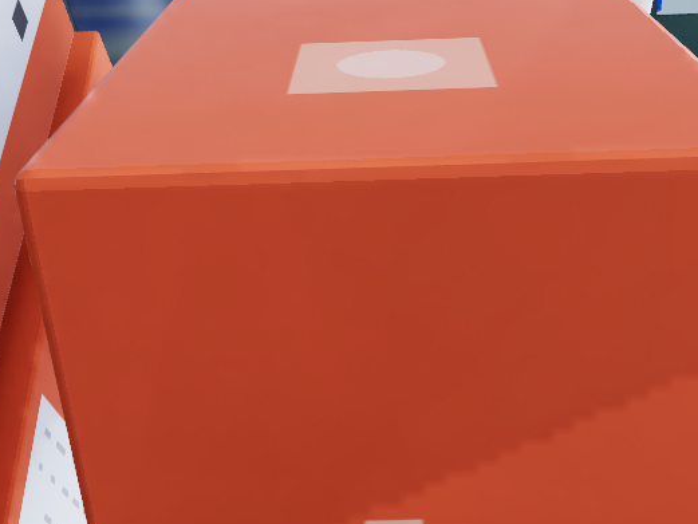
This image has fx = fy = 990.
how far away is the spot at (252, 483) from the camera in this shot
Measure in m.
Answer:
The spot at (252, 483) sits about 0.083 m away.
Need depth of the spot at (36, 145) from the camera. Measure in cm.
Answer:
It's about 24.5 cm away.
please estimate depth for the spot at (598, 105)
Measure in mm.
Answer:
80 mm or so.
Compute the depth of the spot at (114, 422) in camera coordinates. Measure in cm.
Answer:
It's roughly 8.1 cm from the lens.
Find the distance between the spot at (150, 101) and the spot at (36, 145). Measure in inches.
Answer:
About 6.7 in.
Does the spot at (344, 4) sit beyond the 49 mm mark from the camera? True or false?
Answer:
True.
